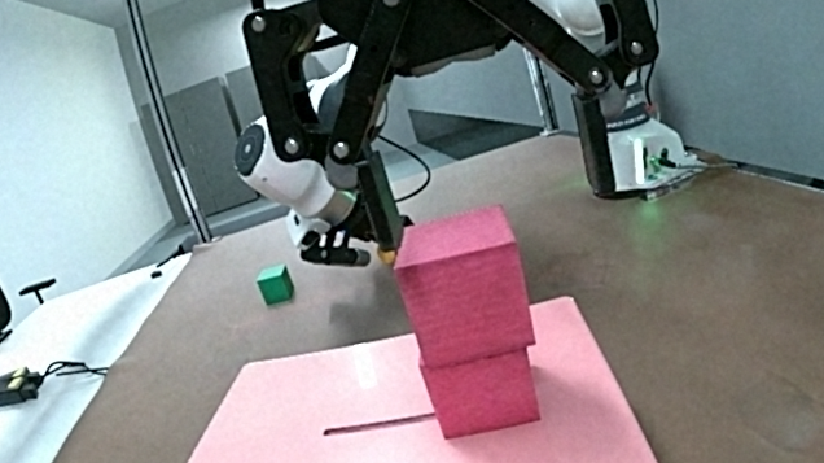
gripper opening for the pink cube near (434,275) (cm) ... 6
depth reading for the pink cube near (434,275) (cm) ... 22
